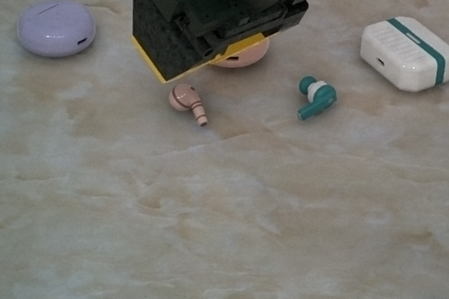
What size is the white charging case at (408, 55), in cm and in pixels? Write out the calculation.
True size ≈ 6.4 cm
Endpoints: (369, 25), (444, 82)
Size in pixels = √((444 - 369)² + (82 - 25)²) = 94 px
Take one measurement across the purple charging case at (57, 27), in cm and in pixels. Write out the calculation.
True size ≈ 5.0 cm
Endpoints: (17, 27), (94, 27)
Size in pixels = 94 - 17 = 77 px
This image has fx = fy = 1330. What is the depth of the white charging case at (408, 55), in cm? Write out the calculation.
Depth = focal length · true size / size in pixels = 1330 · 6.4 / 94 = 90.6 cm
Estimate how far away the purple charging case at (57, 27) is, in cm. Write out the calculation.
Depth = focal length · true size / size in pixels = 1330 · 5.0 / 77 = 86.4 cm
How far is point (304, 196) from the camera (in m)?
0.77
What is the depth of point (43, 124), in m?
0.82
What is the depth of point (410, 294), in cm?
70.9
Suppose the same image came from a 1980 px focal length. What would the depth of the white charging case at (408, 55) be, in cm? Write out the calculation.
Depth = focal length · true size / size in pixels = 1980 · 6.4 / 94 = 134.8 cm
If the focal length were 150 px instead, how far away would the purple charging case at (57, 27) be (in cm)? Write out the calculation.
Depth = focal length · true size / size in pixels = 150 · 5.0 / 77 = 9.7 cm
